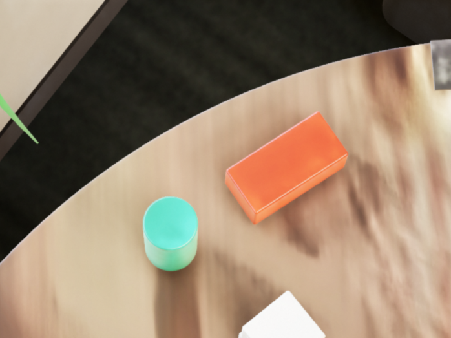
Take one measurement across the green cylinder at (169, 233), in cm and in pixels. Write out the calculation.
True size ≈ 2.8 cm
Edges: (143, 233), (197, 233)
Size in the image = 197 - 143 = 54 px
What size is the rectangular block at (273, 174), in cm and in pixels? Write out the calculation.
True size ≈ 6.3 cm
Edges: (236, 199), (335, 135)
Size in the image = sqrt((335 - 236)^2 + (199 - 135)^2) = 118 px
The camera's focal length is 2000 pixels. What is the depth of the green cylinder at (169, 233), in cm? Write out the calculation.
Depth = focal length * true size / size in the image = 2000 * 2.8 / 54 = 103.7 cm
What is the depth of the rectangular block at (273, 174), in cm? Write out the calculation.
Depth = focal length * true size / size in the image = 2000 * 6.3 / 118 = 106.8 cm
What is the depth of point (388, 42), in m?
2.163
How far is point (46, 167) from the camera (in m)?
2.155
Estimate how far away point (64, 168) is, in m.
2.154
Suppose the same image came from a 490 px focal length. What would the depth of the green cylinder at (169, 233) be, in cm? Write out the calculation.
Depth = focal length * true size / size in the image = 490 * 2.8 / 54 = 25.4 cm
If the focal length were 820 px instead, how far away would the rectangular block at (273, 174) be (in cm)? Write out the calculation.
Depth = focal length * true size / size in the image = 820 * 6.3 / 118 = 43.8 cm
